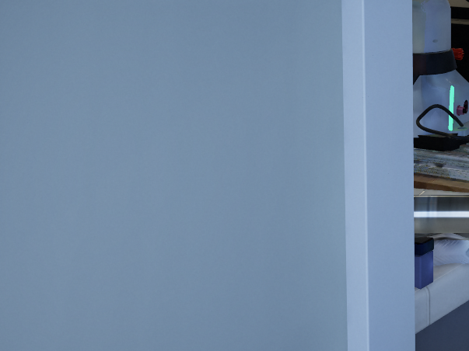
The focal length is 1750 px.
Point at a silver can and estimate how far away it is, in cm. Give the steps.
Location: (452, 217)
Endpoints: (455, 195), (455, 232)
Size in pixels = 232 - 195 = 37 px
Physical size: about 5.0 cm
Depth = focal length * physical size / size in pixels = 1750 * 5.0 / 37 = 236.5 cm
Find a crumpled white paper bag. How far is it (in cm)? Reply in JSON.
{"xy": [457, 251], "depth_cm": 215.6}
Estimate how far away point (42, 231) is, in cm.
135.2
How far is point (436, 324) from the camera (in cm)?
213.9
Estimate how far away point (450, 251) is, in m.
2.154
